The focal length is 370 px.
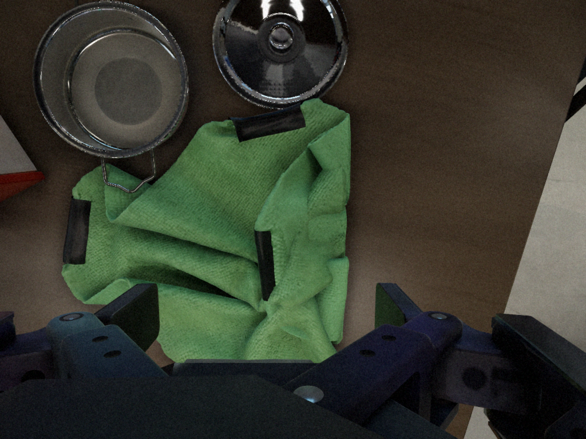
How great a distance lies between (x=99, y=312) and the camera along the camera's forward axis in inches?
4.39

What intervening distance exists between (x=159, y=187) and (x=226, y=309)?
3.90 inches

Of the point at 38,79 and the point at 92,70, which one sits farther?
the point at 92,70

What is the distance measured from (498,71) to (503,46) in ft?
0.062

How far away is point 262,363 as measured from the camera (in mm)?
82

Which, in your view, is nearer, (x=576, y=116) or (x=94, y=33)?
(x=94, y=33)

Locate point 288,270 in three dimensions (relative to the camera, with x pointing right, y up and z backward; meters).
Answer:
(-0.003, -0.034, -0.250)

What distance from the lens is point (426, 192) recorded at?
28.7 cm

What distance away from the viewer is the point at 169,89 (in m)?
0.270

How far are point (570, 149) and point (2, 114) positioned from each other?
1.212m

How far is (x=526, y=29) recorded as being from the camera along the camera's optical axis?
10.90 inches

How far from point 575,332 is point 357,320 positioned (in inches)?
43.05

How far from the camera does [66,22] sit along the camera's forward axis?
236 millimetres

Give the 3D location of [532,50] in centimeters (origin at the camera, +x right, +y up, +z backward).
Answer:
(18.0, 12.7, -27.9)

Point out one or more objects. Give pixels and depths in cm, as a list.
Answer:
- silver pot (79, 79): 26.7 cm

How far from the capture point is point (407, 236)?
0.951 ft

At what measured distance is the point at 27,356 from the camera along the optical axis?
0.306 feet

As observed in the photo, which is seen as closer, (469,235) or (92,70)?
(92,70)
